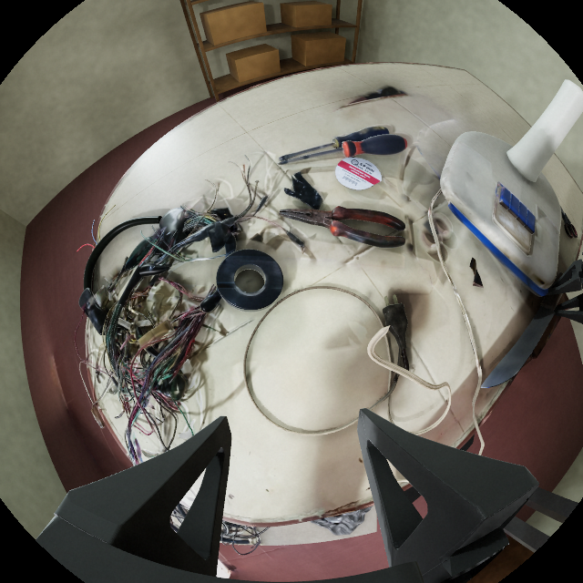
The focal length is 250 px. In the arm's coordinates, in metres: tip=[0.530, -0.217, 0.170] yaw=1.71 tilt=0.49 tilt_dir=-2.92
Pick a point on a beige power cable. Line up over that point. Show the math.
Beige power cable: pixel (385, 364)
Going straight down, the gripper lands at: (298, 384)
Offset right in the image ~ 0.061 m
Offset up in the image ~ 0.021 m
Image right, in the arm's axes = (cos(yaw), sin(yaw)) = (cos(1.71), sin(1.71)) = (-0.139, 0.990)
Image up, in the arm's axes = (-sin(yaw), cos(yaw)) = (-0.990, -0.139)
Move = offset right * image right + offset up * image up = 0.061 * (-0.139, 0.990) + 0.021 * (-0.990, -0.139) = (-0.029, 0.057) m
Goal = tip + move = (0.530, -0.217) + (-0.029, 0.057) = (0.501, -0.160) m
Distance to move = sqrt((-0.029)**2 + 0.057**2) = 0.064 m
Already lined up (within 0.02 m)? 0.064 >= 0.02, so no
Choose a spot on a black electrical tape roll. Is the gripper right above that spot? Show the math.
Black electrical tape roll: pixel (271, 291)
Going straight down, the gripper lands at: (298, 384)
Offset right in the image ~ -0.023 m
Offset up in the image ~ 0.104 m
Image right, in the arm's axes = (cos(yaw), sin(yaw)) = (cos(1.71), sin(1.71)) = (-0.139, 0.990)
Image up, in the arm's axes = (-sin(yaw), cos(yaw)) = (-0.990, -0.139)
Move = offset right * image right + offset up * image up = -0.023 * (-0.139, 0.990) + 0.104 * (-0.990, -0.139) = (-0.100, -0.037) m
Goal = tip + move = (0.530, -0.217) + (-0.100, -0.037) = (0.430, -0.254) m
Distance to move = sqrt((-0.100)**2 + (-0.037)**2) = 0.107 m
Lined up (within 0.02 m)? 0.107 >= 0.02, so no
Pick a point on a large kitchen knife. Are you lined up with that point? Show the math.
Large kitchen knife: pixel (506, 363)
Going straight down, the gripper lands at: (298, 384)
Offset right in the image ~ 0.279 m
Offset up in the image ~ -0.016 m, after correcting for the viewing angle (in raw pixels, the point is above the landing spot)
Image right, in the arm's axes = (cos(yaw), sin(yaw)) = (cos(1.71), sin(1.71)) = (-0.139, 0.990)
Image up, in the arm's axes = (-sin(yaw), cos(yaw)) = (-0.990, -0.139)
Move = offset right * image right + offset up * image up = 0.279 * (-0.139, 0.990) + (-0.016) * (-0.990, -0.139) = (-0.023, 0.278) m
Goal = tip + move = (0.530, -0.217) + (-0.023, 0.278) = (0.507, 0.061) m
Distance to move = sqrt((-0.023)**2 + 0.278**2) = 0.279 m
Lined up (within 0.02 m)? 0.279 >= 0.02, so no
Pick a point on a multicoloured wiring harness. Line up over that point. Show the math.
Multicoloured wiring harness: pixel (170, 234)
Going straight down, the gripper lands at: (298, 384)
Offset right in the image ~ -0.156 m
Offset up in the image ~ 0.190 m
Image right, in the arm's axes = (cos(yaw), sin(yaw)) = (cos(1.71), sin(1.71)) = (-0.139, 0.990)
Image up, in the arm's axes = (-sin(yaw), cos(yaw)) = (-0.990, -0.139)
Move = offset right * image right + offset up * image up = -0.156 * (-0.139, 0.990) + 0.190 * (-0.990, -0.139) = (-0.166, -0.181) m
Goal = tip + move = (0.530, -0.217) + (-0.166, -0.181) = (0.364, -0.398) m
Distance to move = sqrt((-0.166)**2 + (-0.181)**2) = 0.246 m
Already lined up (within 0.02 m)? 0.246 >= 0.02, so no
